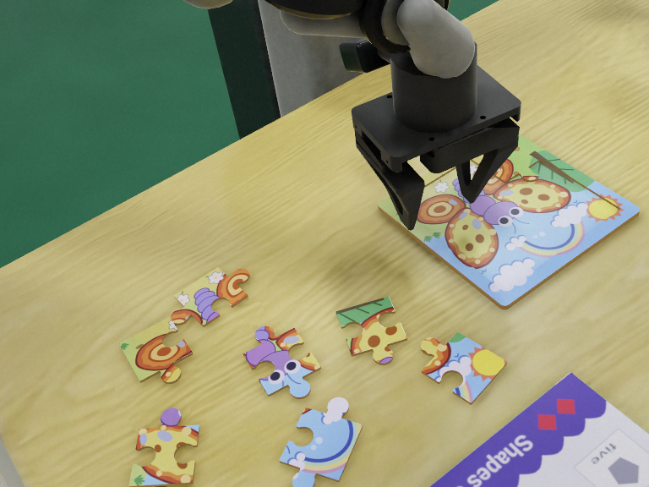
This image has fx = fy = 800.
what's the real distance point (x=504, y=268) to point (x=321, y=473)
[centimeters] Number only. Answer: 21.4
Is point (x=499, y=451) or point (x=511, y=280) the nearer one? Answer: point (x=499, y=451)
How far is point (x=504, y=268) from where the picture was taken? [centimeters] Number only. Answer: 61.1
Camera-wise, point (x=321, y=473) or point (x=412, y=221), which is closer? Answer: point (x=321, y=473)
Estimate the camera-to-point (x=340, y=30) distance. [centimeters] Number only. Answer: 46.4
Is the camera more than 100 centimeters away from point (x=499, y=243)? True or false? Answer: false
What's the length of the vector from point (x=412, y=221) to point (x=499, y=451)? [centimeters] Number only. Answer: 19.2
